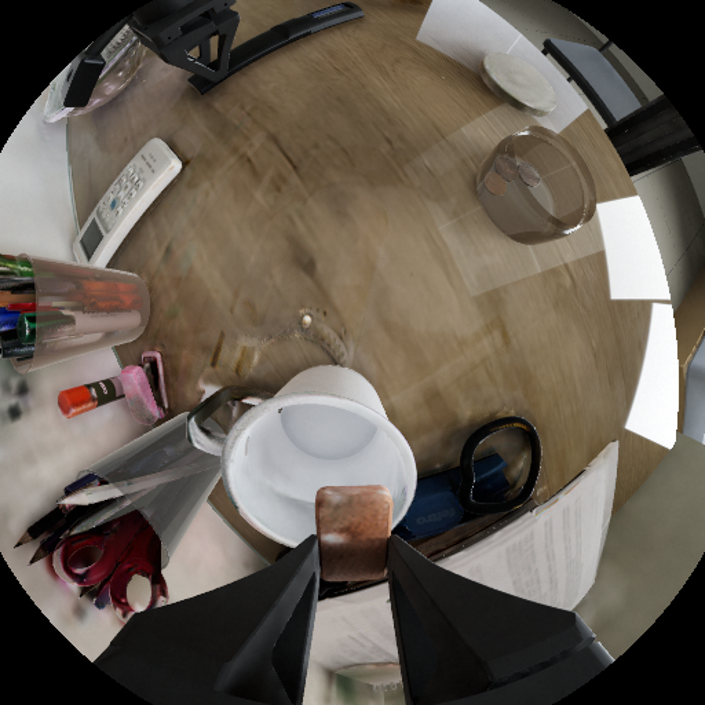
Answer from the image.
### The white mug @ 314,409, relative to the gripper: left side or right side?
Left

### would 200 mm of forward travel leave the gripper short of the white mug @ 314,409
No

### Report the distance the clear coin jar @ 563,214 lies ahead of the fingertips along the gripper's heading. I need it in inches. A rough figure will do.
3 in

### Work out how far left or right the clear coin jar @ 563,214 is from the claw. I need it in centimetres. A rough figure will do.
Right: 18 cm

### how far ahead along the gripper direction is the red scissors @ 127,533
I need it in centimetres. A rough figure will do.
1 cm

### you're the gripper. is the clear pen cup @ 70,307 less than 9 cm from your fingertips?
No

